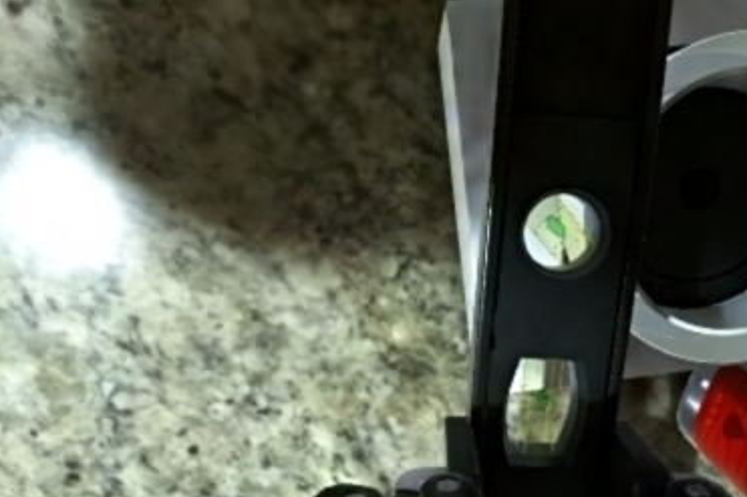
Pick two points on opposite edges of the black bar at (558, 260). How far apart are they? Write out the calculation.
True size ≈ 3.9 cm
Opposite edges: (479, 253), (637, 267)
Size in the image = sqrt((637 - 479)^2 + (267 - 253)^2) = 159 px
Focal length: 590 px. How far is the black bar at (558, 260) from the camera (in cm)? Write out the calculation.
Depth = focal length * true size / size in the image = 590 * 3.9 / 159 = 14.5 cm
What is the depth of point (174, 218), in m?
0.266
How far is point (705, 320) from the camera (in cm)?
20.1
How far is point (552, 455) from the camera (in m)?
0.162
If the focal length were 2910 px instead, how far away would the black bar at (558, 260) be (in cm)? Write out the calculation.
Depth = focal length * true size / size in the image = 2910 * 3.9 / 159 = 71.4 cm
